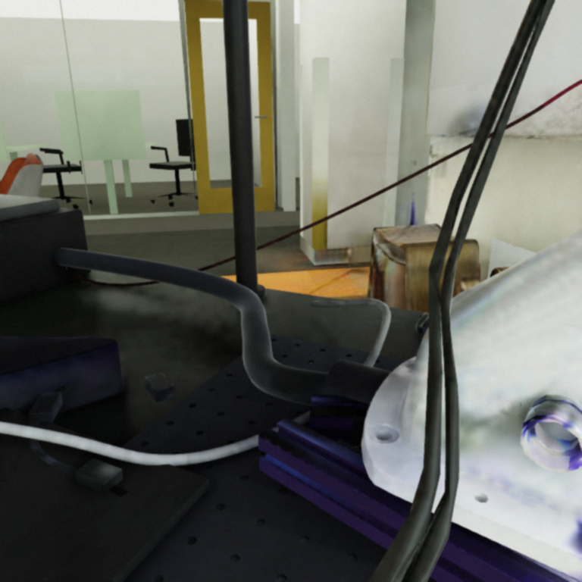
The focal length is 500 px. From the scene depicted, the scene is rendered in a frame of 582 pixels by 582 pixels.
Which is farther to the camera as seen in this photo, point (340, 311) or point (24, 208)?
point (24, 208)

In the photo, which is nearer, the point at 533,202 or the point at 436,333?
the point at 436,333

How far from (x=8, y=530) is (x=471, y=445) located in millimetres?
229

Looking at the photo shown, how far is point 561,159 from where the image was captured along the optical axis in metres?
1.760

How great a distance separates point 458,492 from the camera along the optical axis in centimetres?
21.3

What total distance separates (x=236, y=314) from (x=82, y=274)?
0.287 m

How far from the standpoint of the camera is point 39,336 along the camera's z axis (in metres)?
0.525

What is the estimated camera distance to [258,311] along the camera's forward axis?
47.9cm

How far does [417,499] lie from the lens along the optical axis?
0.146m

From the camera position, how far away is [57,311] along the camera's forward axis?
590 millimetres

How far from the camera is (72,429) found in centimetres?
36.6

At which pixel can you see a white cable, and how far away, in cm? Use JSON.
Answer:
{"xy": [176, 458], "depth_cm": 29.9}

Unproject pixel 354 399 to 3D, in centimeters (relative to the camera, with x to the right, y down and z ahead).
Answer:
(4.2, 7.2, 33.0)

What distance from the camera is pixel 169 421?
0.350 meters

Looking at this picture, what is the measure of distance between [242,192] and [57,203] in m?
0.289

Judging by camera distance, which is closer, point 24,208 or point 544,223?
point 24,208

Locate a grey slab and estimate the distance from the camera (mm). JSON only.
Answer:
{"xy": [26, 208], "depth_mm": 650}

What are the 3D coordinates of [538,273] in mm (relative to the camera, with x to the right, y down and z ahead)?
(108, -7, 217)

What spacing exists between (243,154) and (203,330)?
20.5 cm
